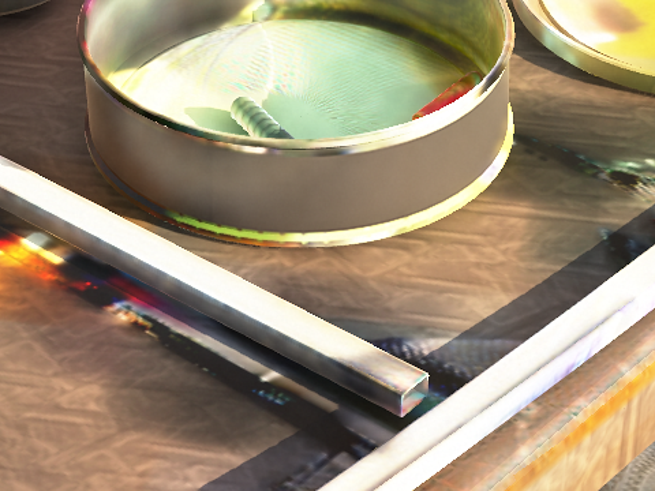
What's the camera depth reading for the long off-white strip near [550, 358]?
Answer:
73.0 cm
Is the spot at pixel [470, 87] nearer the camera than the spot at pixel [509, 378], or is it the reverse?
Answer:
The spot at pixel [509, 378]
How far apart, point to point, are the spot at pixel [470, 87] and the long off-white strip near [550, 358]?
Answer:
14.1 cm
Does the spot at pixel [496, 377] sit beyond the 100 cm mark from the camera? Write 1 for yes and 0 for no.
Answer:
0
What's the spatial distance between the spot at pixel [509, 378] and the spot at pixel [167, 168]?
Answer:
13.0 cm
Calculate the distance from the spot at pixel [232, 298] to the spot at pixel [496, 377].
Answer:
8.2 cm
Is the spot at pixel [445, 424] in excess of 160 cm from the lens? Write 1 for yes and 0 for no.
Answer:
0
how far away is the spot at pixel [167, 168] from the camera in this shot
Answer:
78.8 cm
